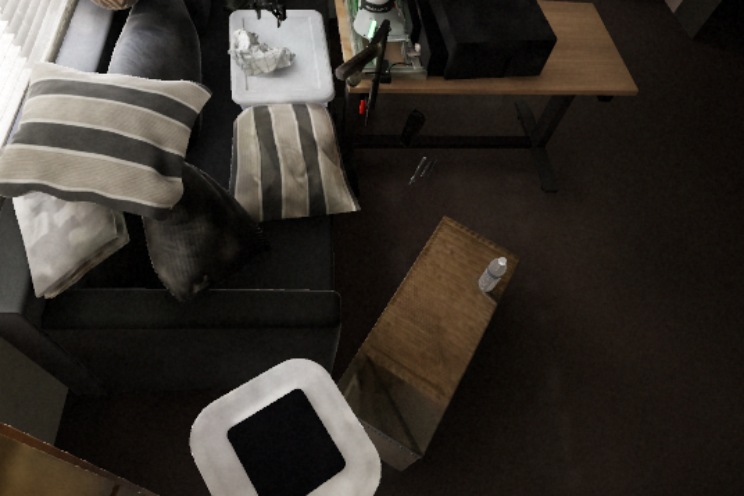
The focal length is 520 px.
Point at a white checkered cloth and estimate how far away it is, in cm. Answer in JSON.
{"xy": [271, 59], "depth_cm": 210.9}
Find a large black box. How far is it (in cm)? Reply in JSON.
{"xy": [482, 36], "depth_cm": 196.8}
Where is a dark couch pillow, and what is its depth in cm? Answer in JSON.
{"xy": [193, 252], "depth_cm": 148.6}
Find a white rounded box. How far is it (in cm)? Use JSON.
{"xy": [251, 463], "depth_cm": 123.8}
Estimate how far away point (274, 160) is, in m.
1.92
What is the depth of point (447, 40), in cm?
200.0
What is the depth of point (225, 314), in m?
1.52
